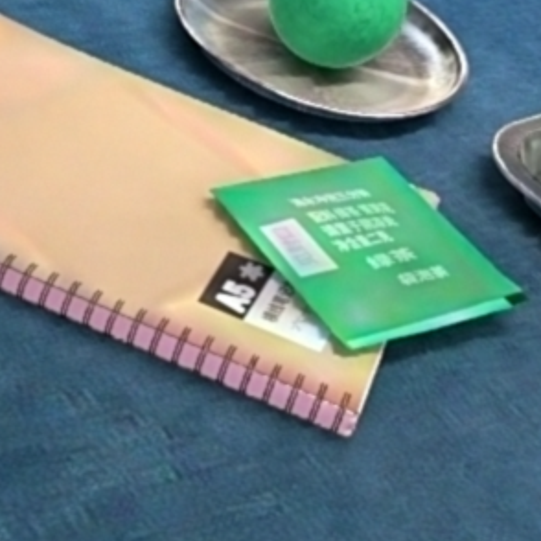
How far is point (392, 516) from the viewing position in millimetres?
494

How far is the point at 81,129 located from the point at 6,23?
7.5 centimetres

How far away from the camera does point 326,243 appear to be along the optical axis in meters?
0.563

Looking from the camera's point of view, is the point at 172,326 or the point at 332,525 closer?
the point at 332,525

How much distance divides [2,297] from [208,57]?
7.44 inches

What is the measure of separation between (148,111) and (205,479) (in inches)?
7.33

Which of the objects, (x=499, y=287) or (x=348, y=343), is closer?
(x=348, y=343)

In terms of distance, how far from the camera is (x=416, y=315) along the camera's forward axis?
55.0cm

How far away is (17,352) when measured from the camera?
50.4cm

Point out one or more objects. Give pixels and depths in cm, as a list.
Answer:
- notebook (32, 184): 55.6 cm
- green packet (381, 275): 55.7 cm

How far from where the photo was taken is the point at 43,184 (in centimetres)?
55.8

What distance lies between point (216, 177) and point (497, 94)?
0.632 feet

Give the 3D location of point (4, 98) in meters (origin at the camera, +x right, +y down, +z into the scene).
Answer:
(-0.105, -0.068, 0.594)

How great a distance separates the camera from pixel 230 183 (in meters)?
0.591

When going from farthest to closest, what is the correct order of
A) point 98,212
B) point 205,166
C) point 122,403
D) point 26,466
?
point 205,166, point 98,212, point 122,403, point 26,466

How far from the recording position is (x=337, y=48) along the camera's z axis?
0.671 metres

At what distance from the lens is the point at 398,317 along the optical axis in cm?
54.5

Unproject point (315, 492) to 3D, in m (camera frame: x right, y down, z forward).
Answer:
(0.014, 0.070, 0.493)
